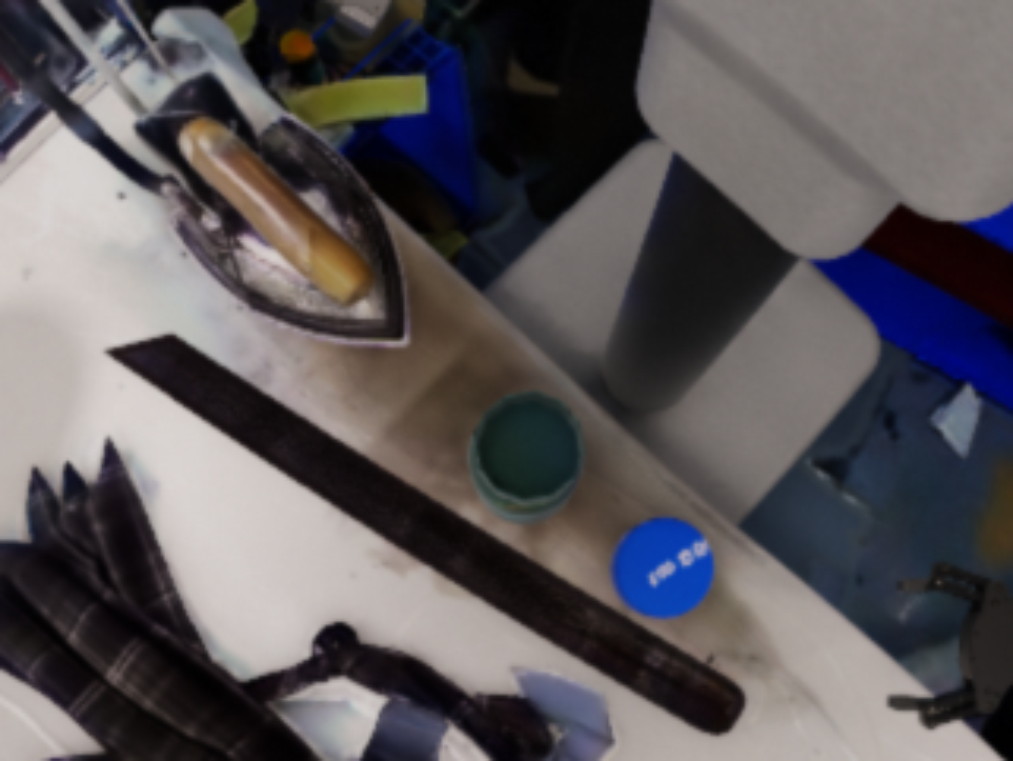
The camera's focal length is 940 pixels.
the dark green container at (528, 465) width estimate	0.073 metres
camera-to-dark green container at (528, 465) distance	0.579 metres
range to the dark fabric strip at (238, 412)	0.735 metres
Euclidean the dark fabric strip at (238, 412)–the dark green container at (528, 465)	0.261 metres
